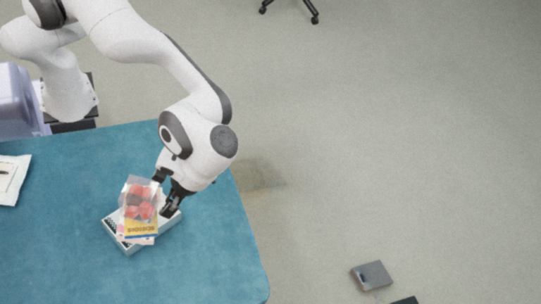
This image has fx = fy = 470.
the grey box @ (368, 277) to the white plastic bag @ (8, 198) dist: 1.53m
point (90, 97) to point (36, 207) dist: 0.40m
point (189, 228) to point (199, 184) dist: 0.42m
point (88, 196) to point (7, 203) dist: 0.22m
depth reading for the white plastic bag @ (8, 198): 1.35m
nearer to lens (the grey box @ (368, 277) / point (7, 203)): Point (7, 203)
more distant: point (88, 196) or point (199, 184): Point (88, 196)
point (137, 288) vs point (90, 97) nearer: Point (137, 288)
